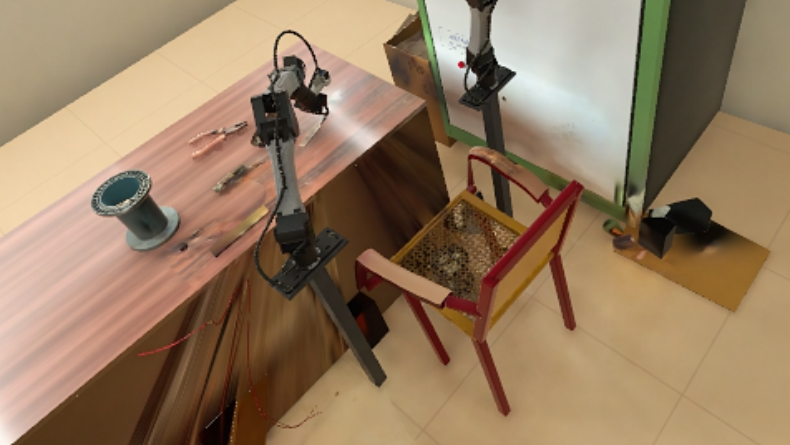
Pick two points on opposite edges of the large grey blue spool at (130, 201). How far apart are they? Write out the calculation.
Physical size: about 23.0 cm
Endpoints: (107, 179), (169, 240)
Size in pixels = sqrt((169 - 107)^2 + (240 - 179)^2) = 87 px
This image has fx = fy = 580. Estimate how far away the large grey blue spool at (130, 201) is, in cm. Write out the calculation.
Distance = focal length * physical size / size in pixels = 580 * 23.0 / 87 = 153.3 cm
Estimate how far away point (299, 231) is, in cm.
143.3
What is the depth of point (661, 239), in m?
2.18
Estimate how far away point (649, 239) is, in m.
2.24
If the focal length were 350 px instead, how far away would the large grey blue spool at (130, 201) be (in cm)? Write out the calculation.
Distance = focal length * physical size / size in pixels = 350 * 23.0 / 87 = 92.5 cm
